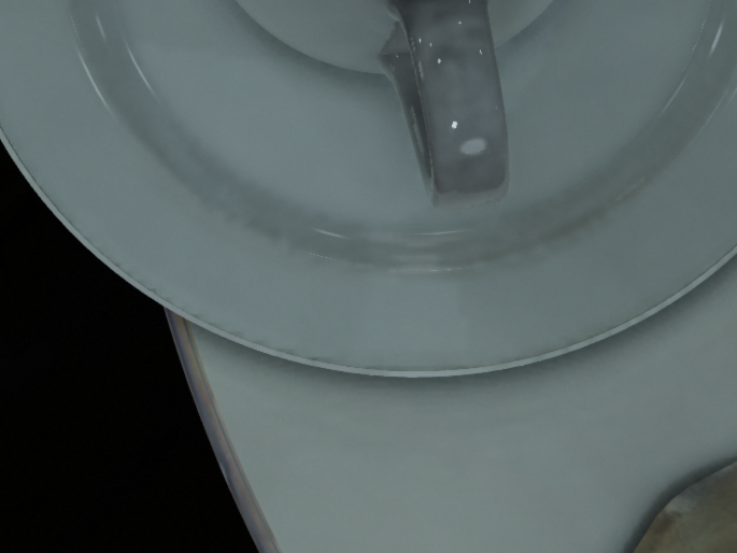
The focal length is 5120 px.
Input: How far is the spot at (73, 373) located from the spot at (334, 151), in mm?
Output: Straight line: 754 millimeters.
Input: Could you estimate how far the spot at (334, 151) is from the camera, in mm?
Output: Its depth is about 1038 millimeters.
Input: Which one's nearer, the spot at (73, 373) or the spot at (220, 72)?
Output: The spot at (220, 72) sits closer.
